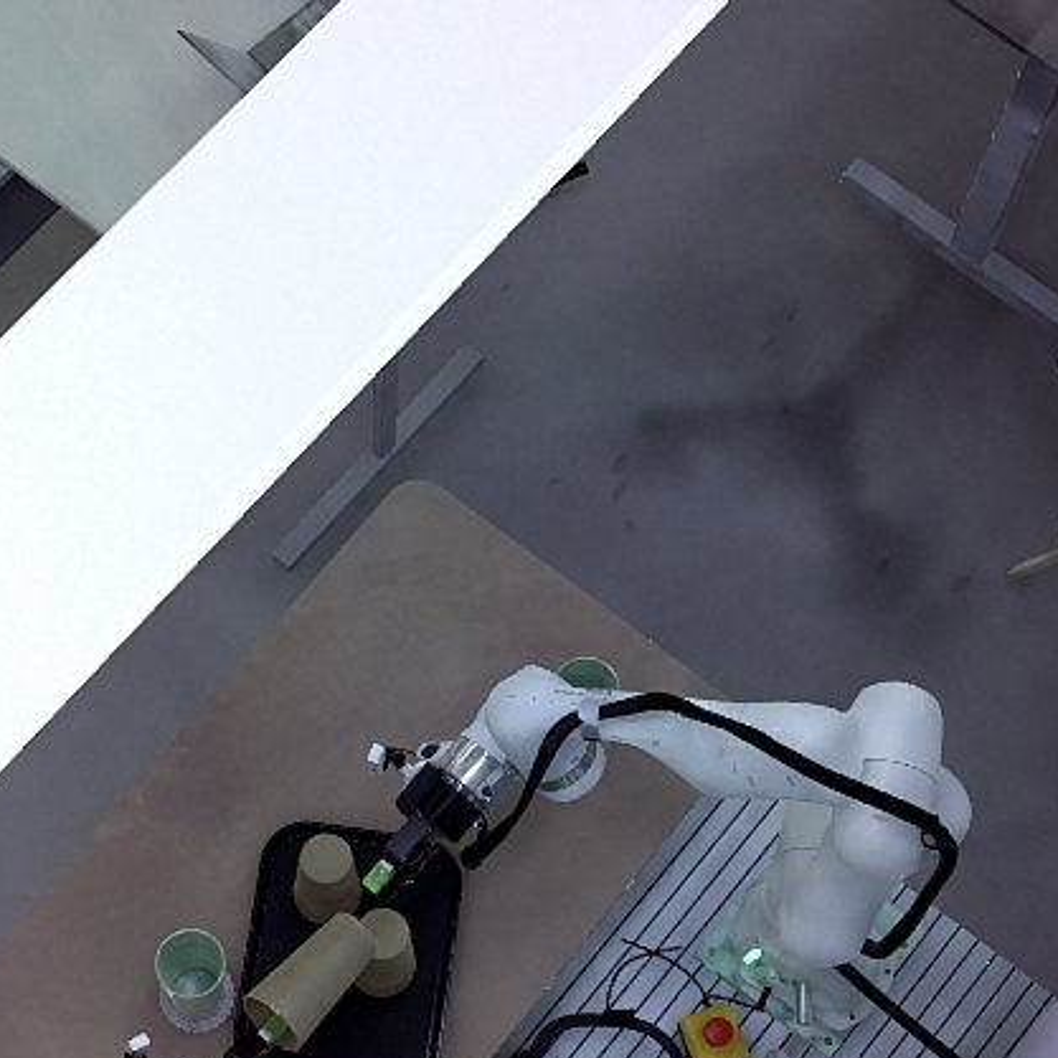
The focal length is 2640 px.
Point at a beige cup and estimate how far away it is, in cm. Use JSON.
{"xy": [341, 947], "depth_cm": 312.1}
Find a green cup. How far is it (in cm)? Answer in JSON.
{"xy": [199, 978], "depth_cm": 343.9}
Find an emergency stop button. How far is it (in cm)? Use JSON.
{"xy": [701, 1041], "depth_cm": 350.0}
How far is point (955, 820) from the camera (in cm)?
299.6
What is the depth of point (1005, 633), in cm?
457.9
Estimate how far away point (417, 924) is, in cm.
346.9
